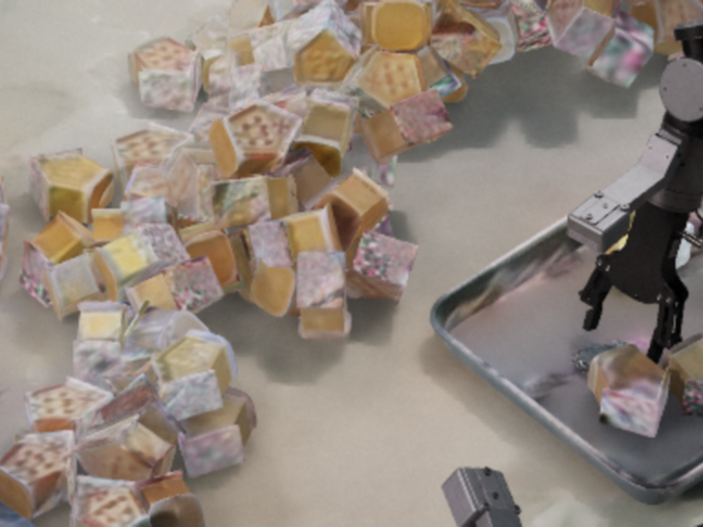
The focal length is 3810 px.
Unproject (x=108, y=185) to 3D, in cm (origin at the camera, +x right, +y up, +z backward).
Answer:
(-23.6, 7.6, -370.9)

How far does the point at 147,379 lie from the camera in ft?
11.175

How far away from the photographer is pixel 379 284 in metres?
3.576

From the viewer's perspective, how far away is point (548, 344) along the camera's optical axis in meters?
3.569

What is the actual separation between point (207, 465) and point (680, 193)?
495 millimetres

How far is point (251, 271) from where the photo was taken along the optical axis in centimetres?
357.5

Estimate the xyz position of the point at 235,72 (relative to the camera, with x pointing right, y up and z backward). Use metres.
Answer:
(-0.115, 0.190, -3.780)

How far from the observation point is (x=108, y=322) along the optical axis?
348.4 centimetres

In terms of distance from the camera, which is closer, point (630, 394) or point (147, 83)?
point (630, 394)

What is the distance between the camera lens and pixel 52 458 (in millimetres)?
3369

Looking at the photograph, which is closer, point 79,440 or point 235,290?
point 79,440

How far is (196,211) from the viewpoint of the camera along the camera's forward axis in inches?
141.90

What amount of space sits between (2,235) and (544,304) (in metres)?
0.516

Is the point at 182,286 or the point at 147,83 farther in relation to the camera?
the point at 147,83

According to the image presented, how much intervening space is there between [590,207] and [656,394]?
191mm

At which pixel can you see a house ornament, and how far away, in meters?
[700,383], 3.464 meters

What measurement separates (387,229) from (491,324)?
14.3 centimetres

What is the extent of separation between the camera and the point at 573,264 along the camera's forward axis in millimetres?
3662
